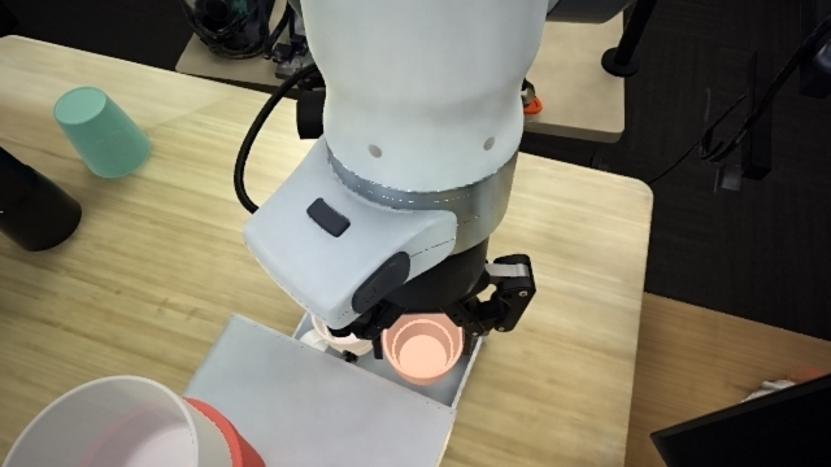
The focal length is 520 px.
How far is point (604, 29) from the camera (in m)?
0.863
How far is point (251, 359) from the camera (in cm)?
34.0
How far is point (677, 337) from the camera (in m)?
0.685
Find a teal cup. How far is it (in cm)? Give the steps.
Position in the image: (118, 152)
Endpoints: (77, 151), (123, 111)
Size in the image = √((123 − 77)² + (151 − 111)²) = 61 px
Real size ≈ 6.7 cm
Distance from the camera = focal length × real size / size in the image = 520 × 6.7 / 61 = 57.1 cm
